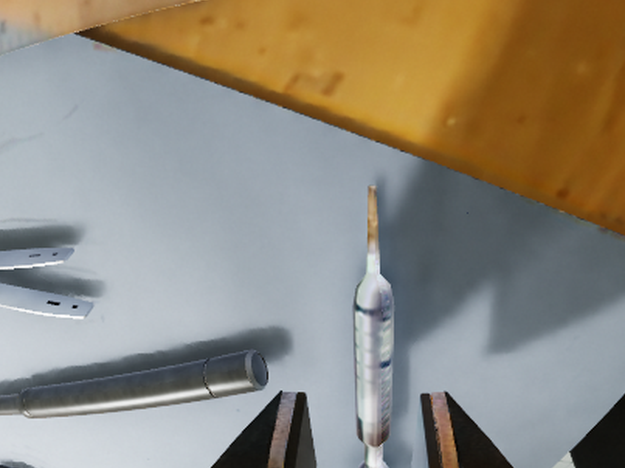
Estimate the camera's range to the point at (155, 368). Around 12.8 cm
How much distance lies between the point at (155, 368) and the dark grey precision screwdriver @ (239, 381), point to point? Around 3.1 cm
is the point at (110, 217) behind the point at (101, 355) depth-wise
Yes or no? No
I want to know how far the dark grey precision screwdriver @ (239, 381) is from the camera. Around 11.2 cm
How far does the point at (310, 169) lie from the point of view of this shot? Around 9.6 cm
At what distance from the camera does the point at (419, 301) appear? Around 10.9 cm
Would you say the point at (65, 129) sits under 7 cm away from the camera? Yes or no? No
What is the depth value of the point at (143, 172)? Around 10.0 cm
